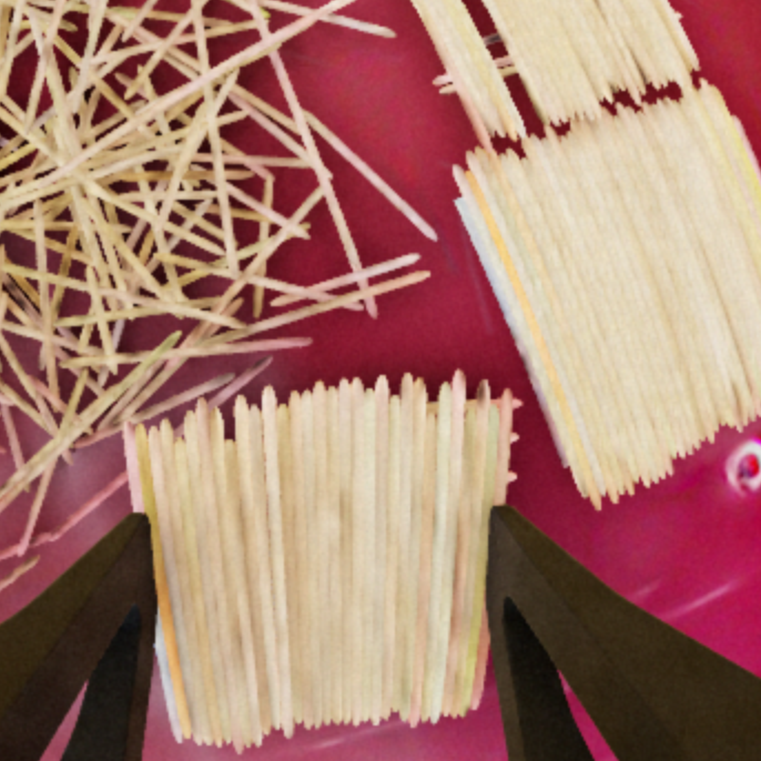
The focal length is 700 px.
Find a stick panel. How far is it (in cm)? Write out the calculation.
Location: (322, 582)
Endpoints: (155, 585), (487, 534)
Span in pixels = √((487 − 155)² + (585 − 534)²) = 336 px
Physical span ≈ 5.5 cm
Depth = focal length × physical span / span in pixels = 700 × 5.5 / 336 = 11.5 cm
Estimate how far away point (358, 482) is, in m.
0.11
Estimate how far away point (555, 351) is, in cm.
12.4
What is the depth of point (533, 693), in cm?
8.9
